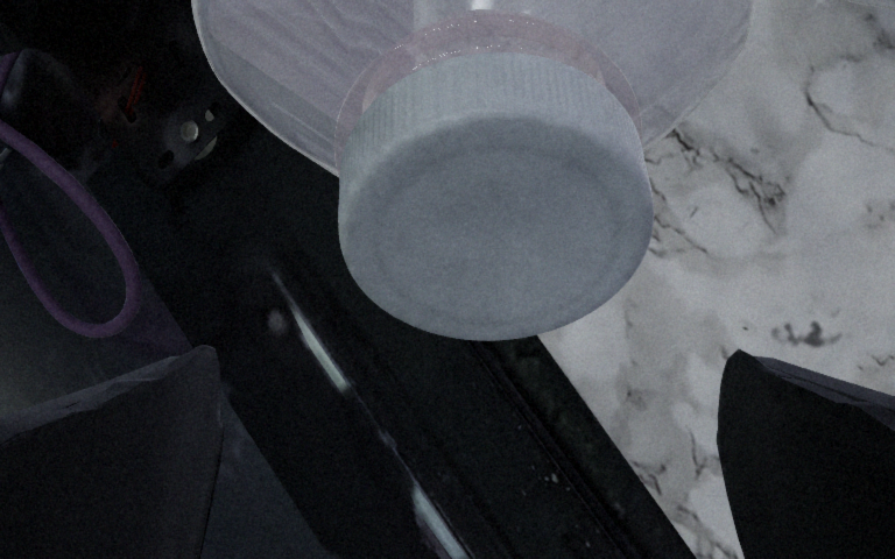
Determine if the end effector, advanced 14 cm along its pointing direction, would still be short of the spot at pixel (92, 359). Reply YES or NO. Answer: YES
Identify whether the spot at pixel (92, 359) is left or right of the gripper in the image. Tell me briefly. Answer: It's left for the spot at pixel (92, 359).
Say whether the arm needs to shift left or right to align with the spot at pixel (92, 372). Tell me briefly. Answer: From what I can see, left.
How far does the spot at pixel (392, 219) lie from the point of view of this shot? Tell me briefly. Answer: Estimated at 11.0 cm.
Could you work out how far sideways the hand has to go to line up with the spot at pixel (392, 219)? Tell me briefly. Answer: 0.9 cm to the left or so.
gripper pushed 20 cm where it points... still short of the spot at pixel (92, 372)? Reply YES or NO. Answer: YES
